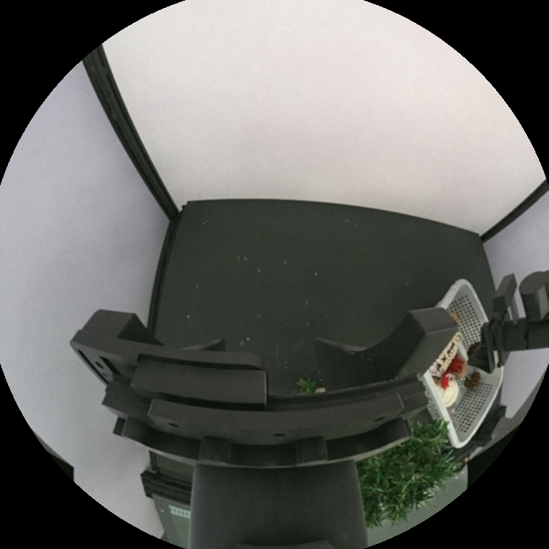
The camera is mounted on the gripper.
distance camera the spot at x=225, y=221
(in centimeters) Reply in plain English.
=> The spot at x=225, y=221 is at a depth of 46.7cm.
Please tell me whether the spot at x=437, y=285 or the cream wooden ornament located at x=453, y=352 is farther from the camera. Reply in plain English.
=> From the camera's viewpoint, the farther of the spot at x=437, y=285 and the cream wooden ornament located at x=453, y=352 is the spot at x=437, y=285.
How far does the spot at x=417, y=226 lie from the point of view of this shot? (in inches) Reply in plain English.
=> The camera is separated from the spot at x=417, y=226 by 19.3in.
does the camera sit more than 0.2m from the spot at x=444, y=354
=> yes
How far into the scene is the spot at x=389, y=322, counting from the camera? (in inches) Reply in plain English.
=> Measured from the camera, the spot at x=389, y=322 is 15.3in away.
